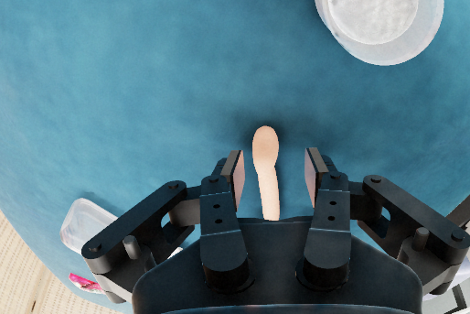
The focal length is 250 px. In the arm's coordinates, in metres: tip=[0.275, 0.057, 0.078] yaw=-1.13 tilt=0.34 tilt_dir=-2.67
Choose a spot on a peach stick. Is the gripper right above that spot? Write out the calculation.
Peach stick: at (261, 157)
Going straight down, the gripper lands at: (273, 147)
Gap right in the picture ≈ -0.008 m
Gap up in the picture ≈ -0.007 m
Picture right, in the arm's axes = (cos(yaw), sin(yaw)) = (cos(-1.13), sin(-1.13)) = (0.427, -0.904)
Picture up, in the arm's axes = (-sin(yaw), cos(yaw)) = (0.904, 0.427)
Move = gap right · picture right + gap up · picture up = -0.008 · (0.427, -0.904) + (-0.007) · (0.904, 0.427) = (-0.010, 0.004) m
New position = tip + move = (0.275, 0.057) + (-0.010, 0.004) = (0.265, 0.061) m
Length of the move = √((-0.010)² + 0.004²) = 0.011 m
Lined up (within 0.02 m)? 0.011 < 0.02, so yes
